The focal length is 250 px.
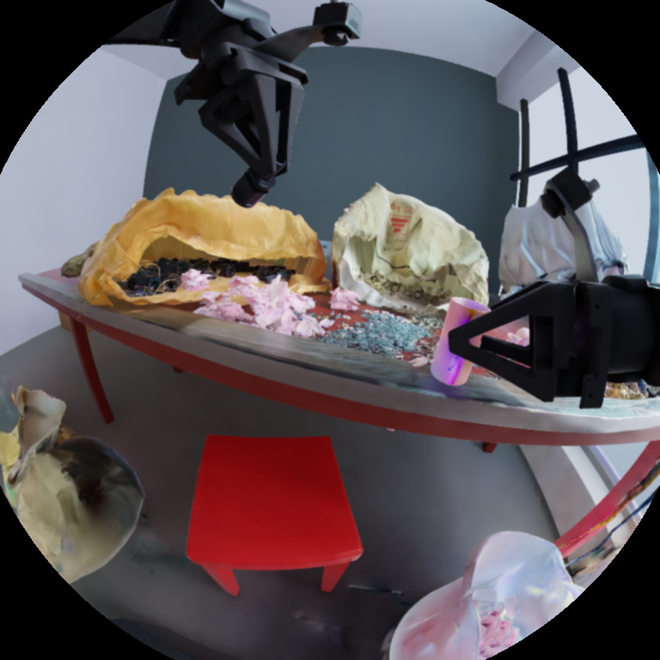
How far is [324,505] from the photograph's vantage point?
330 mm

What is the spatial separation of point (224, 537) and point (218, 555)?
3.2 cm

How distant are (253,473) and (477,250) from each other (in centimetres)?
68.3

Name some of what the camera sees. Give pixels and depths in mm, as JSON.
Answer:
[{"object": "red stool", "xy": [254, 487], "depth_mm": 341}, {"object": "orange sack", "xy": [230, 229], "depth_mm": 423}, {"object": "beige sack", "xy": [101, 495], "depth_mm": 239}]

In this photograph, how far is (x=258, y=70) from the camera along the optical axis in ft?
0.319

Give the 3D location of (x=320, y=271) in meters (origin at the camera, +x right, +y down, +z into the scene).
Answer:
(-0.020, -0.116, 0.487)

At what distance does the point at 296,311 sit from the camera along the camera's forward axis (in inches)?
12.09

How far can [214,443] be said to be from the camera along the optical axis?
1.342 feet

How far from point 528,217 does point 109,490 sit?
103.0 cm

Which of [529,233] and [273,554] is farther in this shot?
[529,233]

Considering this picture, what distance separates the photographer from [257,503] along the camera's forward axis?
1.033 ft

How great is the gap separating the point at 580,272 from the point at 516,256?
53.2 cm

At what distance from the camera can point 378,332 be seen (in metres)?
0.291

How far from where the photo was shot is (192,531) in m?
0.239

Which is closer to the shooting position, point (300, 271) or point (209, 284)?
point (209, 284)

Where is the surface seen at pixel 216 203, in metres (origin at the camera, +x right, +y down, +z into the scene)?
(-0.202, -0.226, 0.378)

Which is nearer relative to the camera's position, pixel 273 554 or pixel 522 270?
pixel 273 554

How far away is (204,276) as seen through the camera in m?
0.375
